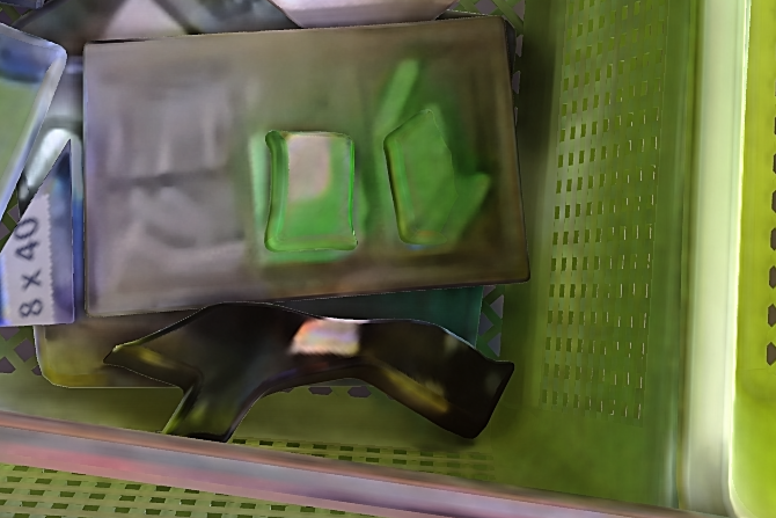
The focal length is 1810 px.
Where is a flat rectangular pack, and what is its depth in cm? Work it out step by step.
Location: (205, 197)
Endpoints: (83, 180), (517, 144)
Size in the image = sqrt((517 - 83)**2 + (180 - 144)**2) = 435 px
Physical size ~ 15.2 cm
Depth = focal length * physical size / size in the image = 1810 * 15.2 / 435 = 63.2 cm
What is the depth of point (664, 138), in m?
0.562
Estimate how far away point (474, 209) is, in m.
0.641
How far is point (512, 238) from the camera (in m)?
0.640
